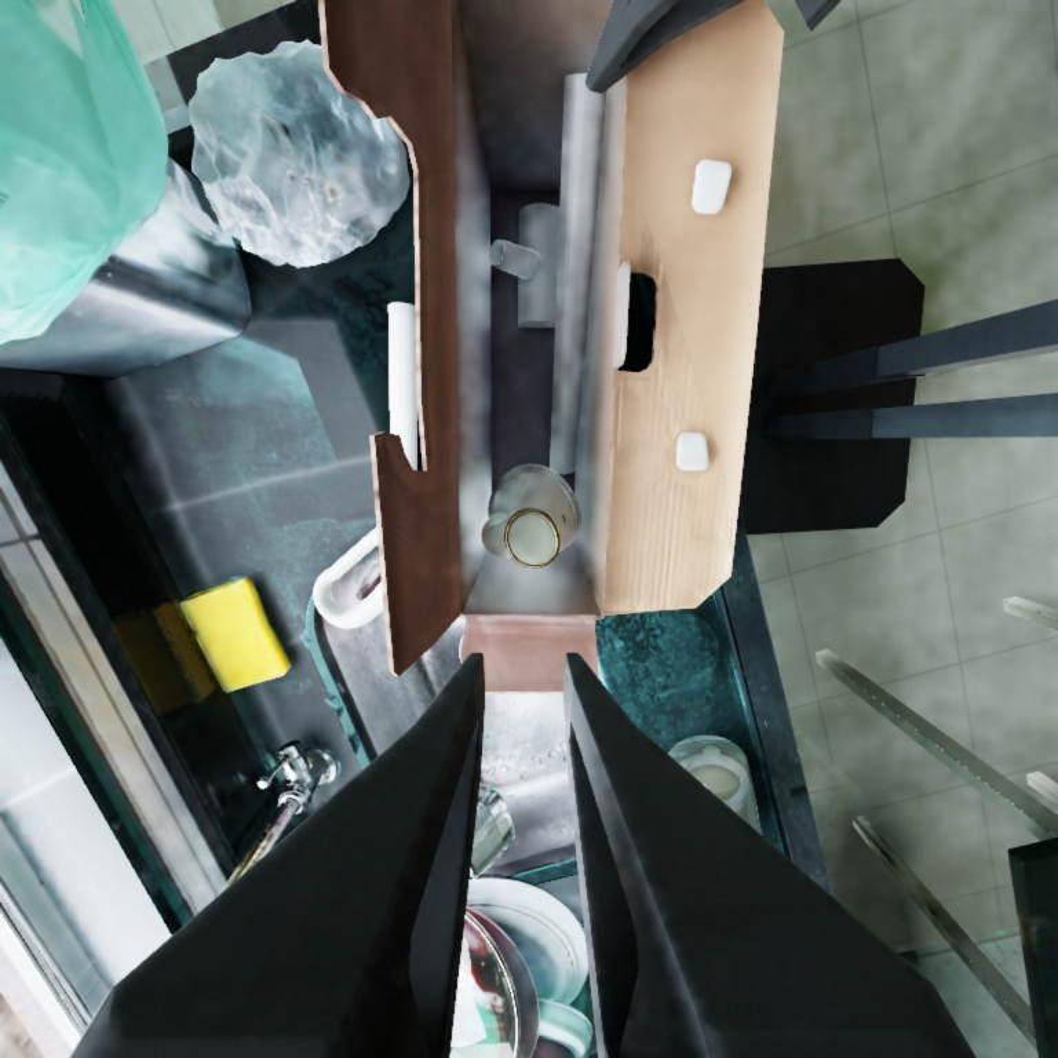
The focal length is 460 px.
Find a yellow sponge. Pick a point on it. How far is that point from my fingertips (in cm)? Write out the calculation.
Where the fingertips would meet: pixel (524, 674), depth ≈ 10.9 cm
Yellow sponge: pixel (254, 648), depth ≈ 48.6 cm
Forward = object depth - fingertip depth = 48.6 - 10.9 = 37.7 cm
Right of the fingertips ≈ -29.0 cm
Down from the fingertips ≈ 9.2 cm
Total distance = sqrt(forward^2 + right^2 + down^2) = sqrt(37.7^2 + (-29.0)^2 + 9.2^2) = 48.4 cm
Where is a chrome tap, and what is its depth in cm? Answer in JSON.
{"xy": [298, 768], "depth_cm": 49.6}
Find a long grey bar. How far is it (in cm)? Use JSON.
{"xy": [587, 166], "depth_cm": 29.5}
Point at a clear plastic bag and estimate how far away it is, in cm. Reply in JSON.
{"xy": [285, 124], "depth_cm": 30.7}
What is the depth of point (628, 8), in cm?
18.7
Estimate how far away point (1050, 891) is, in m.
0.720
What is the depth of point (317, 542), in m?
0.486
